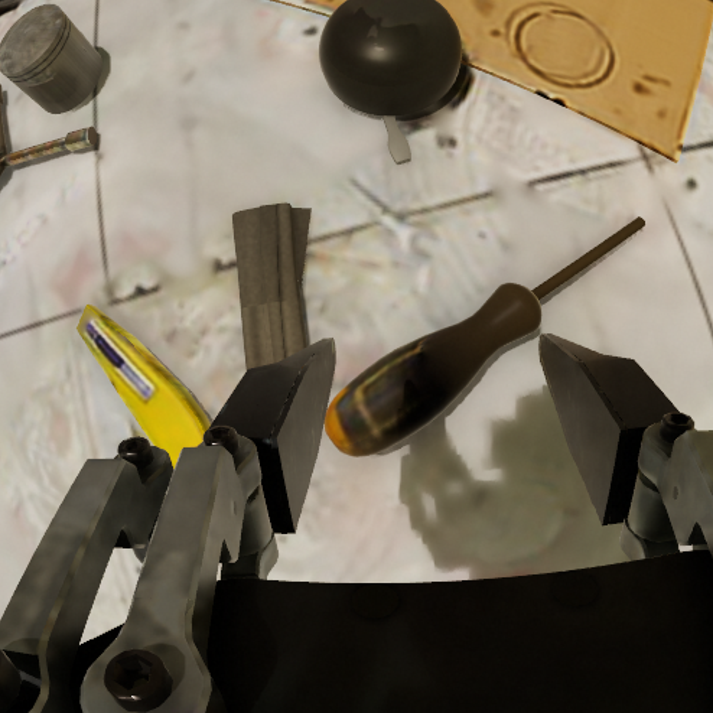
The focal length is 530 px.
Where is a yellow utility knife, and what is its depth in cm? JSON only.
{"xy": [129, 365], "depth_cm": 24.2}
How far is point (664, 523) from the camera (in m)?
0.07
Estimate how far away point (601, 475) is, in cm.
8.6
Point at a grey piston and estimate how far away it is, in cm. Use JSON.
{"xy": [42, 54], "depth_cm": 23.8}
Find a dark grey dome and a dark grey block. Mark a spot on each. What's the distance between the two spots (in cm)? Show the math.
Dark grey dome: pixel (368, 59), depth ≈ 24.6 cm
Dark grey block: pixel (269, 335), depth ≈ 24.5 cm
Offset across the image ≈ 14.3 cm
Depth offset = 24.6 − 24.5 = 0.1 cm
Straight-line distance = √(offset across the image² + depth offset²) = √(14.3² + 0.1²) = 14.3 cm
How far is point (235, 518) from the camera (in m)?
0.06
